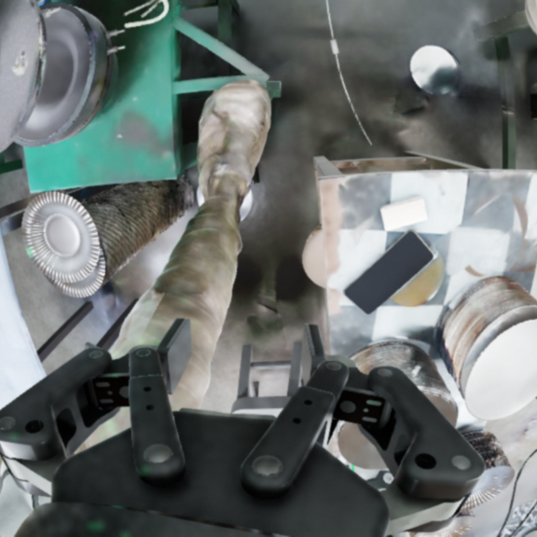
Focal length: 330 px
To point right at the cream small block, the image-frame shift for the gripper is up.
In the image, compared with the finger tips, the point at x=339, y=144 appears higher.
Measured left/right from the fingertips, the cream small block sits 9.1 inches to the right.
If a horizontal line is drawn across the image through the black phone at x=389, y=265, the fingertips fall below it.
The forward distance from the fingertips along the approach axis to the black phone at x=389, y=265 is 14.7 inches.
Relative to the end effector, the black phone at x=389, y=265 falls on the right.
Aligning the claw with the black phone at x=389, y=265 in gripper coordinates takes 8.3 inches to the right and 2.1 inches down.
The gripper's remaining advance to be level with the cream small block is 14.0 inches.
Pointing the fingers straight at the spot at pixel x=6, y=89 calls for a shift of 12.3 inches to the left and 8.7 inches up.
